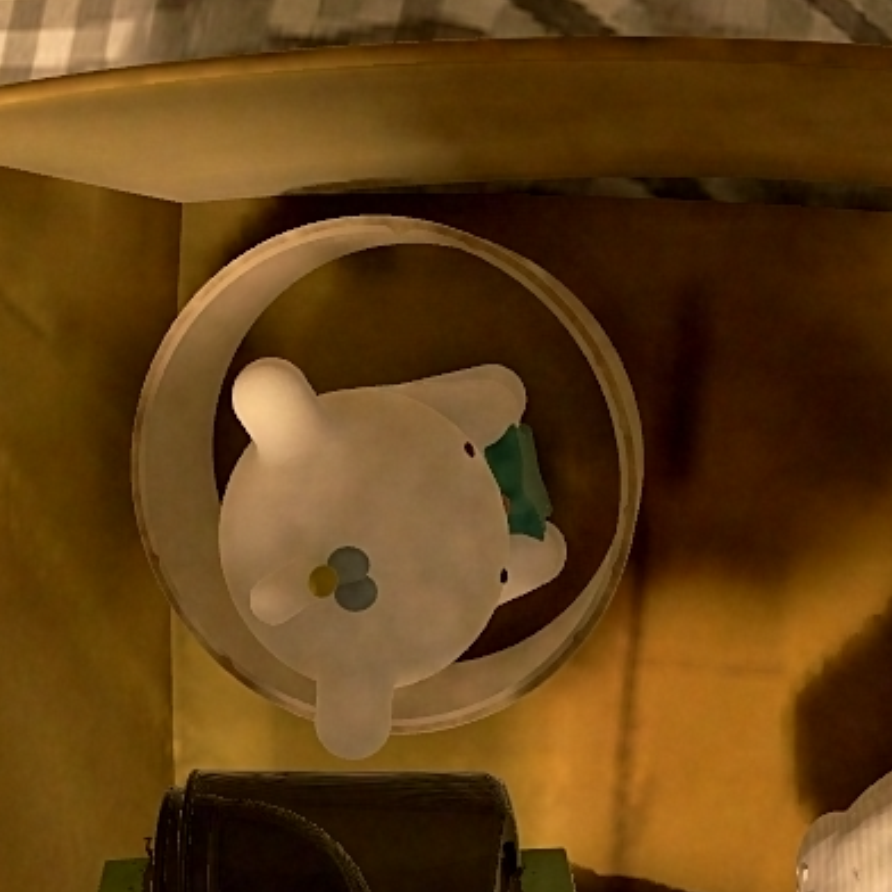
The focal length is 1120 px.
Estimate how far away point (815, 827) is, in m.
0.164
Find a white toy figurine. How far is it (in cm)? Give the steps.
Position in the image: (394, 478)
Edges: (386, 741), (397, 384)
Apparent size = sqrt((397 - 386)^2 + (741 - 384)^2) = 357 px
Actual size: about 5.1 cm
Distance from the camera = focal length * actual size / apparent size = 1120 * 5.1 / 357 = 16.0 cm
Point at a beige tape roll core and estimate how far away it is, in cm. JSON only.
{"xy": [219, 326], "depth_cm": 19.1}
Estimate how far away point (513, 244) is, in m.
0.190
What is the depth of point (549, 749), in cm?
20.5
